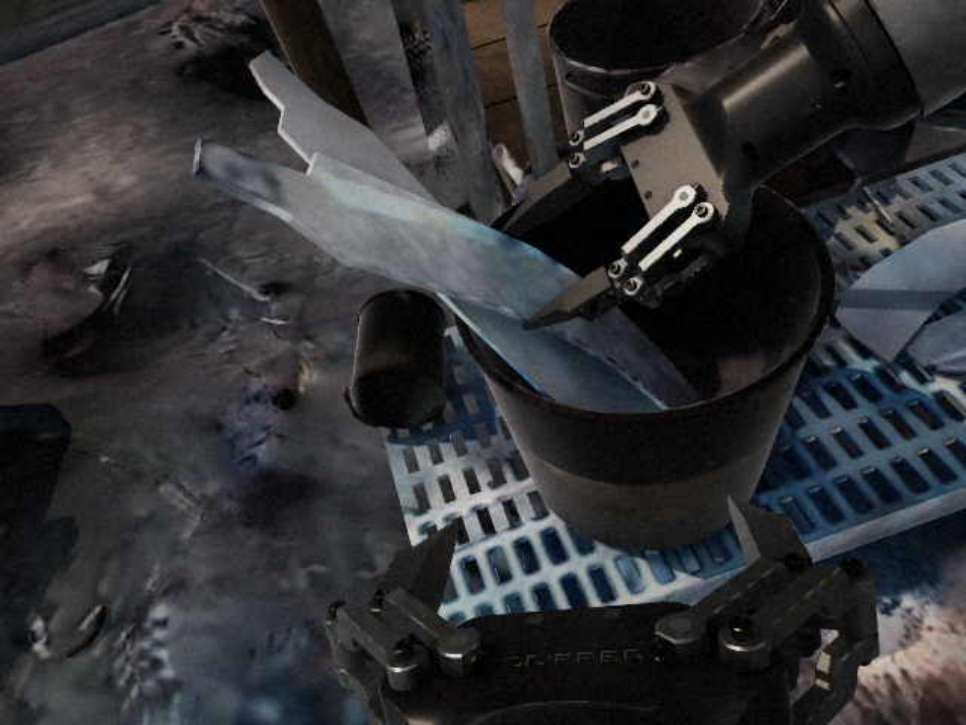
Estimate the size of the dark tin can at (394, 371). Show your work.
True size ≈ 11.6 cm
Endpoints: (394, 288), (394, 428)
Apparent size = 428 − 288 = 140 px
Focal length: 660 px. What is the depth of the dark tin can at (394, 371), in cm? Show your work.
Depth = focal length × true size ÷ apparent size = 660 × 11.6 ÷ 140 = 54.7 cm
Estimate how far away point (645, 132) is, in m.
0.325
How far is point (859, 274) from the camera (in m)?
0.557
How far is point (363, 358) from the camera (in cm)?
51.5
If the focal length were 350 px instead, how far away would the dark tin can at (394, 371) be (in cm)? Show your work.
Depth = focal length × true size ÷ apparent size = 350 × 11.6 ÷ 140 = 29.0 cm
